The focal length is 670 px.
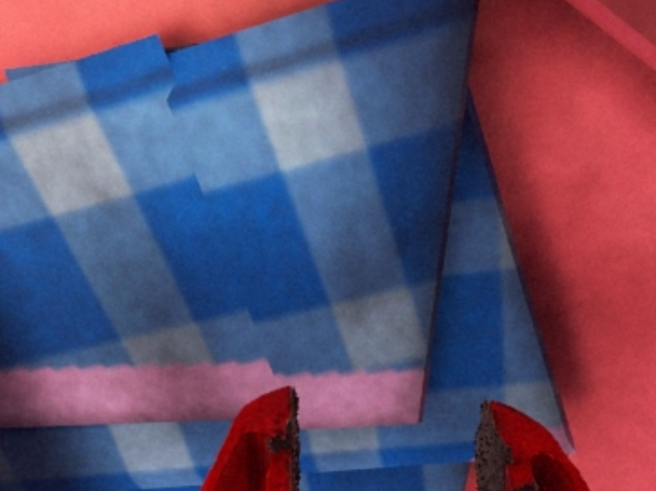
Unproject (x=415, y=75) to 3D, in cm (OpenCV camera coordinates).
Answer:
(1.3, -2.5, 9.8)

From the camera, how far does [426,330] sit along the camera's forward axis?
118 millimetres

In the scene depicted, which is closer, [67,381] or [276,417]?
[276,417]

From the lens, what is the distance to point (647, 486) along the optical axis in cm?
15.7

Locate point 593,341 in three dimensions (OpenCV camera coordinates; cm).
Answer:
(5.5, 2.0, 13.8)

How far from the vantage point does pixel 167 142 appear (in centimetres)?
10.4

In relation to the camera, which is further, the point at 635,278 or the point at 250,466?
the point at 635,278

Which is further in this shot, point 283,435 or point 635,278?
point 635,278

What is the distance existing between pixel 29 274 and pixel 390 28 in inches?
2.89

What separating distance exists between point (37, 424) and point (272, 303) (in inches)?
2.24

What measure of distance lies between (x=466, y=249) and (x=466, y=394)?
0.105 feet

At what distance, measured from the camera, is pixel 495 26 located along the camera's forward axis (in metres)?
0.110

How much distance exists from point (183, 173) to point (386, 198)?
0.106ft

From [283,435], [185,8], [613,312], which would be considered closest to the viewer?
[283,435]

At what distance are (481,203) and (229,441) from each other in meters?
0.055

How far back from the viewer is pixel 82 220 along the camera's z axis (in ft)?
0.364

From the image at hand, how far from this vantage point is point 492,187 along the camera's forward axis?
110 millimetres

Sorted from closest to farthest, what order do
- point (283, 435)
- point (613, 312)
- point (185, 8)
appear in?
point (283, 435)
point (185, 8)
point (613, 312)

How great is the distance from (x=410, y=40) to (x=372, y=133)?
15 mm

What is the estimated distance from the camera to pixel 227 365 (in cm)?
12.4

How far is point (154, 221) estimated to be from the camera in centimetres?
11.0

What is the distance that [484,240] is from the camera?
4.51 inches

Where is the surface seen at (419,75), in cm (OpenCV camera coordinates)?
(1.3, -2.5, 9.8)
